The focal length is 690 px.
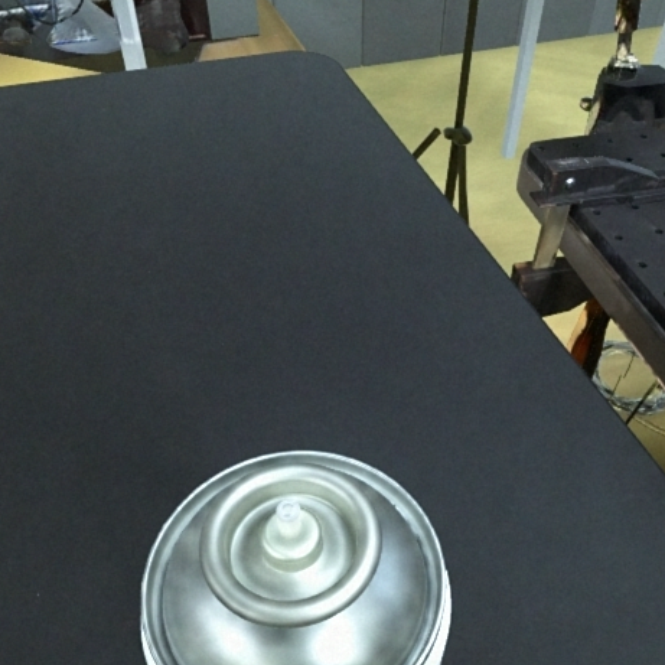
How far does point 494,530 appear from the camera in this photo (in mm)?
320

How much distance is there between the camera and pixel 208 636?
114mm

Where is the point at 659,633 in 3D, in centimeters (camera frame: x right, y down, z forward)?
(14.0, 12.8, 28.2)

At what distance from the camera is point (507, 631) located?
28.4 cm

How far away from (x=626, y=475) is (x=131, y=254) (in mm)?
345

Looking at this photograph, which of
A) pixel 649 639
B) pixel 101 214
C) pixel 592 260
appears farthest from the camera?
pixel 101 214

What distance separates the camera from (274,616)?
0.108 m

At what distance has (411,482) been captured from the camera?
34.0 centimetres

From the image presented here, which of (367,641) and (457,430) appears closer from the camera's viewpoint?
(367,641)

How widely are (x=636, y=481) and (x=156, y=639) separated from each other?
28.6 centimetres

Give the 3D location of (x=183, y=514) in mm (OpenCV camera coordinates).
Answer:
(-30, 37, 140)

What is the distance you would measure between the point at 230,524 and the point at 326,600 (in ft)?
0.078

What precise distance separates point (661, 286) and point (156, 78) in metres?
0.516

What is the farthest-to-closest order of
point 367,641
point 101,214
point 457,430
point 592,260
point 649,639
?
point 101,214 > point 592,260 > point 457,430 > point 649,639 > point 367,641

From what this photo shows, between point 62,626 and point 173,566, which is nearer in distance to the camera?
point 173,566

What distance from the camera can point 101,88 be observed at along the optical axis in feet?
2.223

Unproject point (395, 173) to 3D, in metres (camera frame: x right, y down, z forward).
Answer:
(0.052, -0.127, 0.558)

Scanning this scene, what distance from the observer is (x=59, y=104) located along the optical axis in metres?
0.653

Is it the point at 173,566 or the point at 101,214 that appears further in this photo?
the point at 101,214

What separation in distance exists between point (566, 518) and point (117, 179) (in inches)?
16.61

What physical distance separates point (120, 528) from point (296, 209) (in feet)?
0.918

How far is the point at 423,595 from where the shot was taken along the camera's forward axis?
0.409ft

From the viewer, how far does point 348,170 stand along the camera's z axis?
0.562 metres
